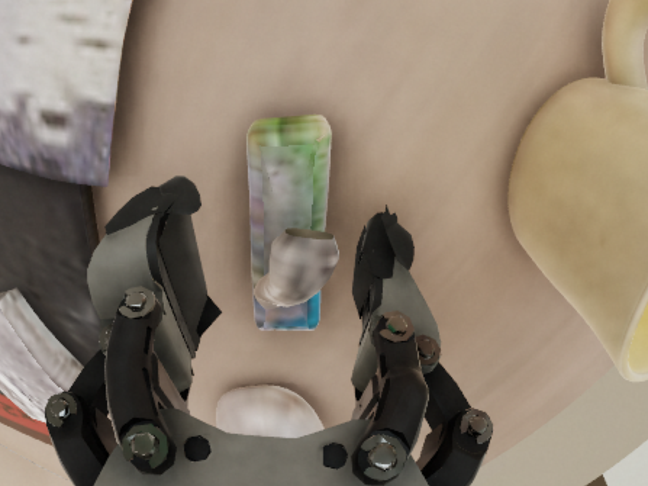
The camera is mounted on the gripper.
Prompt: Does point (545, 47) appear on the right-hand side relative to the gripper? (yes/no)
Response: Yes

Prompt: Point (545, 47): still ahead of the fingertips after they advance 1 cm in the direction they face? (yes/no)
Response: Yes

